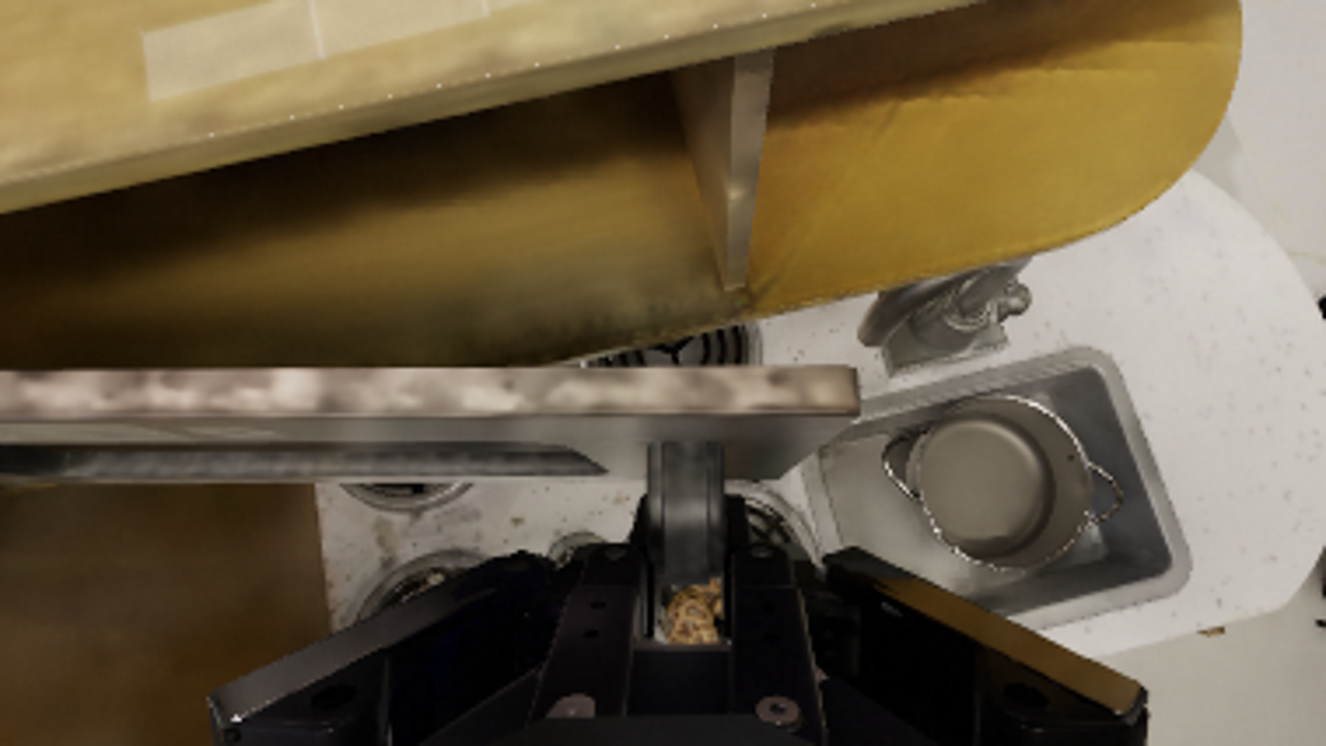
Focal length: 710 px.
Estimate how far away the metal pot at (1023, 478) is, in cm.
55.2
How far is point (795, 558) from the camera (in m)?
0.153
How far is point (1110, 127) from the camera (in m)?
0.313
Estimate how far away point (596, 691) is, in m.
0.092
